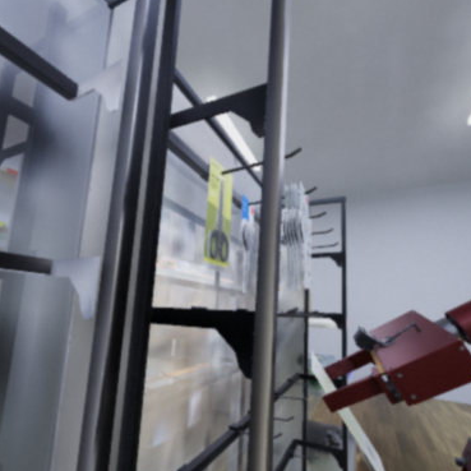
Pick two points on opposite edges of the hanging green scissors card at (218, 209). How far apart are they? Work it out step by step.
Actual size ≈ 19.3 cm
Edges: (216, 264), (220, 164)
Apparent size = sqrt((220 - 216)^2 + (264 - 164)^2) = 100 px
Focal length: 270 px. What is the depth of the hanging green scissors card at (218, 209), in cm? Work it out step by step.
Depth = focal length * actual size / apparent size = 270 * 19.3 / 100 = 52.1 cm
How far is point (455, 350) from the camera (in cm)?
28.4
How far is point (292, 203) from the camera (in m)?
0.59
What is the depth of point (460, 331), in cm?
33.8
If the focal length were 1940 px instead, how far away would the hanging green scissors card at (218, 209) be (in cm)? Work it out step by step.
Depth = focal length * actual size / apparent size = 1940 * 19.3 / 100 = 374.4 cm
